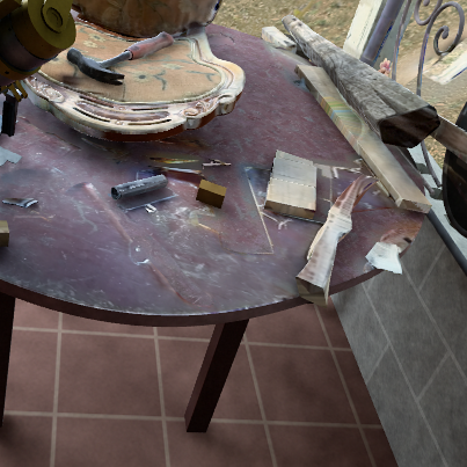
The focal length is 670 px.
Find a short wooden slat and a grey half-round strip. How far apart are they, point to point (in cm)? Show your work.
Short wooden slat: pixel (291, 170), depth ~ 135.9 cm
Grey half-round strip: pixel (116, 195), depth ~ 118.4 cm
Difference in the image plane ~ 34.2 cm
Depth difference = 135.9 - 118.4 = 17.5 cm
Straight-line distance = sqrt(difference in the image plane**2 + depth difference**2) = sqrt(34.2**2 + 17.5**2) = 38.4 cm
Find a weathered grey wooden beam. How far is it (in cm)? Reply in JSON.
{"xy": [391, 97], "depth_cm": 145.9}
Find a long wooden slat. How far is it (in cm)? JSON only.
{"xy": [370, 152], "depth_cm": 149.3}
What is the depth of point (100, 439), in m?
1.680
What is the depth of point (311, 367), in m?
2.040
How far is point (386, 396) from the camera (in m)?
1.913
